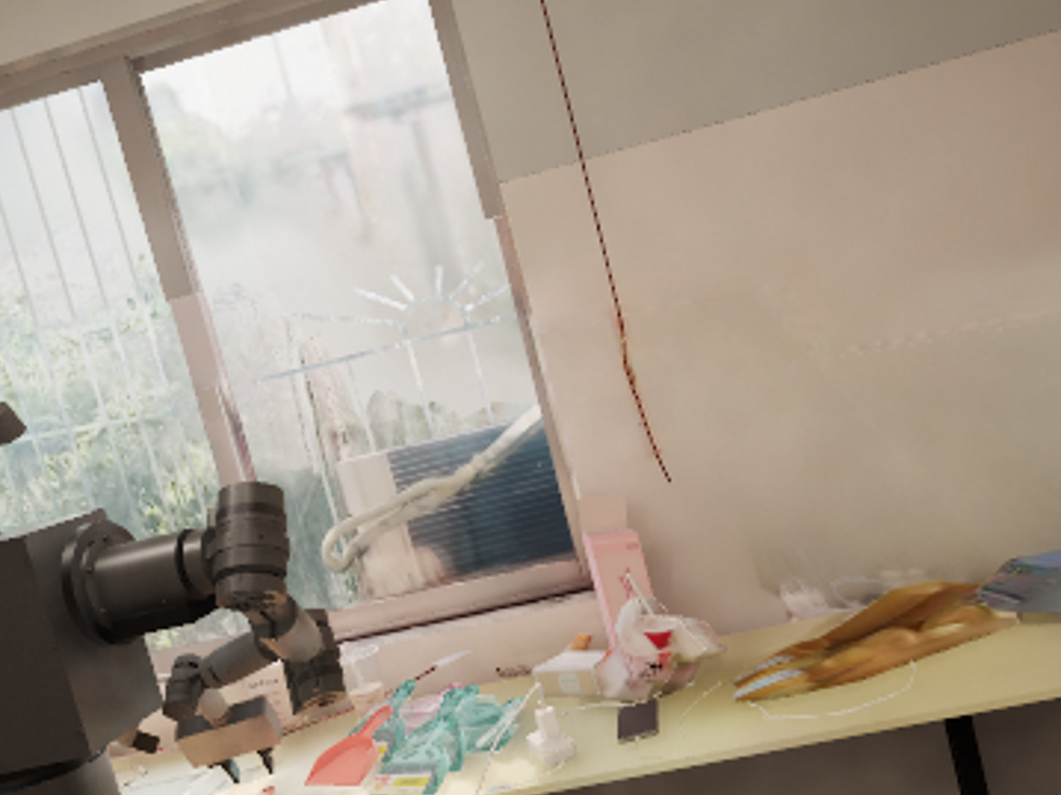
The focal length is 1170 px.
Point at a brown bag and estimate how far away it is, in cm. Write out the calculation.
Pixel: (876, 630)
Edge pixels: (735, 685), (980, 597)
Size in pixels = sqrt((980 - 735)**2 + (685 - 597)**2) = 260 px
True size ~ 46.9 cm
Depth = focal length * true size / size in pixels = 1170 * 46.9 / 260 = 211.1 cm
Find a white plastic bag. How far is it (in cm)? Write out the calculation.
Pixel: (654, 639)
Edge pixels: (621, 700), (672, 617)
Size in pixels = sqrt((672 - 621)**2 + (700 - 617)**2) = 97 px
True size ~ 17.7 cm
Depth = focal length * true size / size in pixels = 1170 * 17.7 / 97 = 213.5 cm
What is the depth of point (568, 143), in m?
2.29
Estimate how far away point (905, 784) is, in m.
2.39
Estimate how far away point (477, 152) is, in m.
2.43
